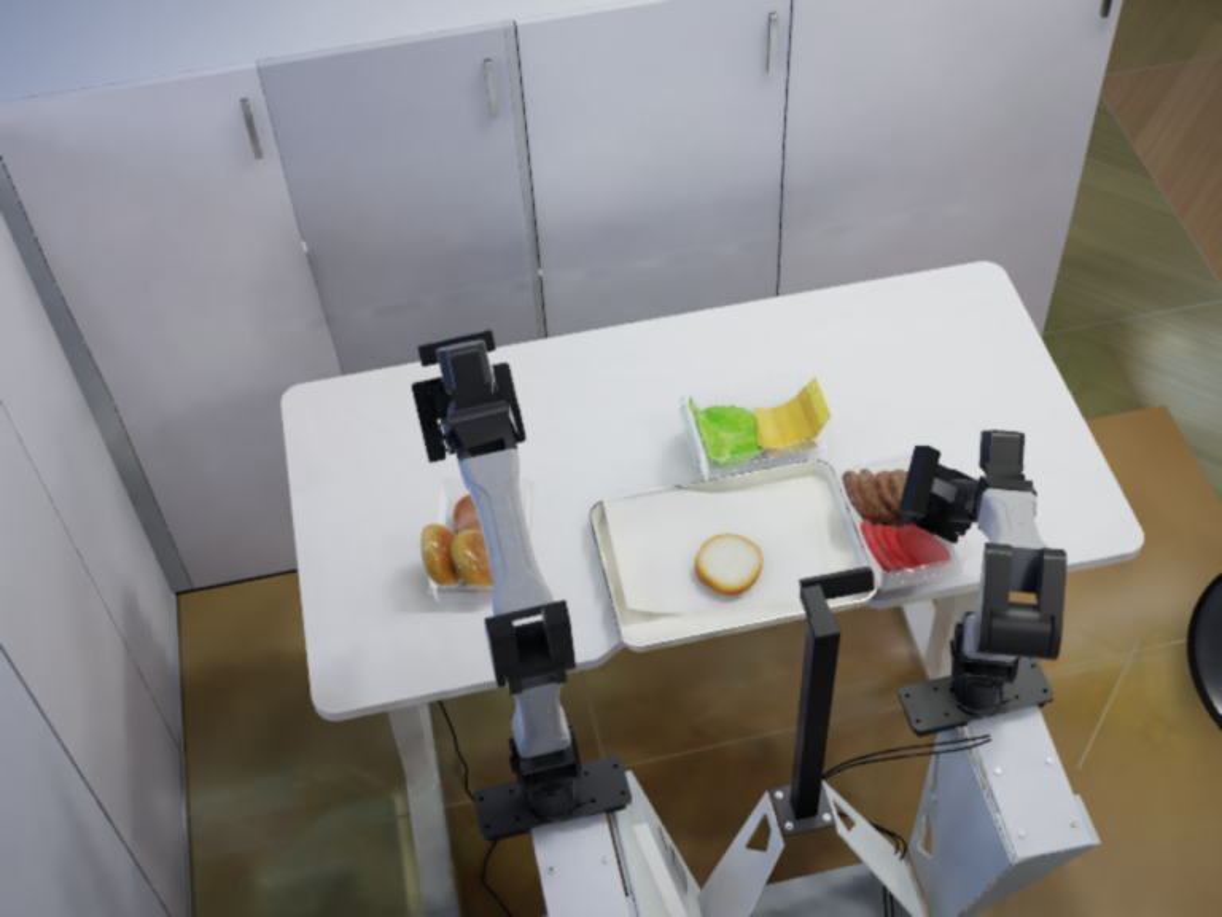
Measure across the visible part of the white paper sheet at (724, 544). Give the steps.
True size ≈ 29.7 cm
Edge pixels: (614, 555), (819, 536)
Size in pixels = √((819 - 614)² + (555 - 536)²) = 206 px
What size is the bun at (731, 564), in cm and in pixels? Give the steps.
True size ≈ 9.1 cm
Edge pixels: (700, 549), (757, 578)
Size in pixels = √((757 - 700)² + (578 - 549)²) = 64 px
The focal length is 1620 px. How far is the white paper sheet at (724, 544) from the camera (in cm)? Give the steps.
Distance = focal length · true size / size in pixels = 1620 · 29.7 / 206 = 233.6 cm
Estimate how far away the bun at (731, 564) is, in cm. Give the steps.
Distance = focal length · true size / size in pixels = 1620 · 9.1 / 64 = 230.3 cm
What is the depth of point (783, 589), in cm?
226.4
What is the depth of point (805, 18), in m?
2.515
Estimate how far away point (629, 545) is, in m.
2.302
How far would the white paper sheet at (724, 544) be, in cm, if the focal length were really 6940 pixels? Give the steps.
Distance = focal length · true size / size in pixels = 6940 · 29.7 / 206 = 1000.6 cm
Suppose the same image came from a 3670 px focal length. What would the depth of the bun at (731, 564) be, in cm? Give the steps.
Distance = focal length · true size / size in pixels = 3670 · 9.1 / 64 = 521.8 cm
